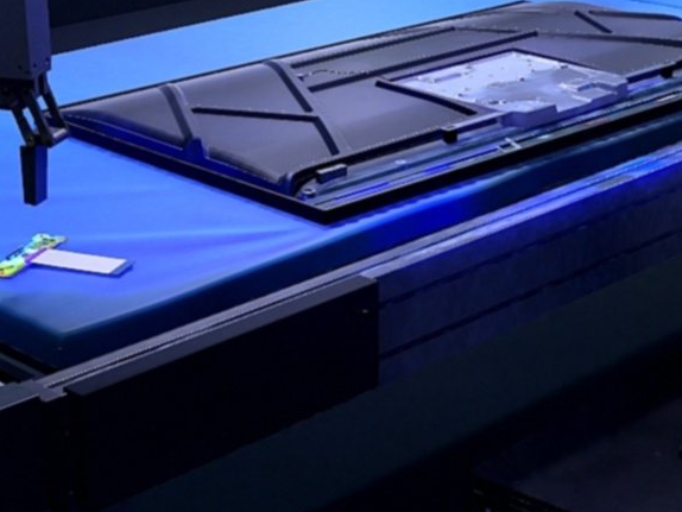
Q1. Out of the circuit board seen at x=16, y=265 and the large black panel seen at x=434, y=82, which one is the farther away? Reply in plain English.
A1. The large black panel sits farther back.

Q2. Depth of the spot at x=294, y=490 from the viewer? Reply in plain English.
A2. It's about 2.85 m away.

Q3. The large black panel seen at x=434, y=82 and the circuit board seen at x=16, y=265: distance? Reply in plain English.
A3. It's about 0.68 m.

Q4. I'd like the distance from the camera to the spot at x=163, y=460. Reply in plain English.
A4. About 1.47 m from the camera.

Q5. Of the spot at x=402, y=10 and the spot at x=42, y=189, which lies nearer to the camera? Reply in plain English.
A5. The spot at x=42, y=189.

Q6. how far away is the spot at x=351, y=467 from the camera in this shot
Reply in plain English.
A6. The camera is 2.93 m from the spot at x=351, y=467.

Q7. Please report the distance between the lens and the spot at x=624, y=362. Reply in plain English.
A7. The spot at x=624, y=362 sits about 3.33 m away.

